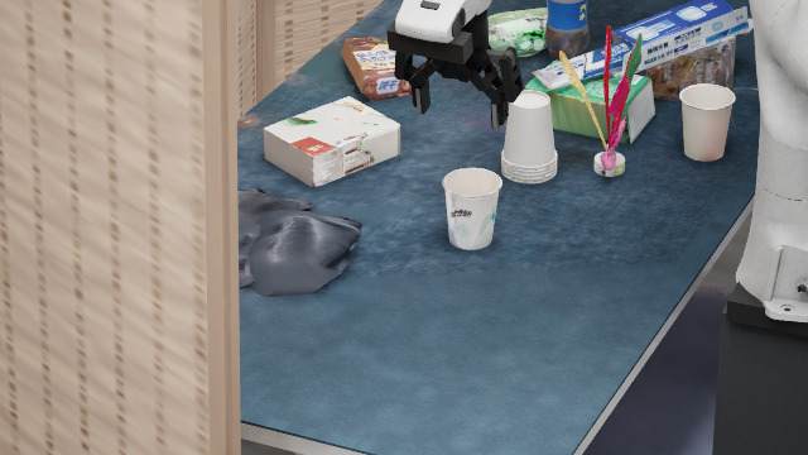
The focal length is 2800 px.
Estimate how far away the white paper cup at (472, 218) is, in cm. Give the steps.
Real span ≈ 10.2 cm
Edge pixels: (472, 168), (472, 249)
Apparent span = 249 - 168 = 81 px
Distance from the camera = focal length × real span / apparent span = 2800 × 10.2 / 81 = 352.6 cm
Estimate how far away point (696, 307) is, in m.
4.00
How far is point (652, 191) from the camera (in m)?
3.60
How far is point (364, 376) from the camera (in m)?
3.22
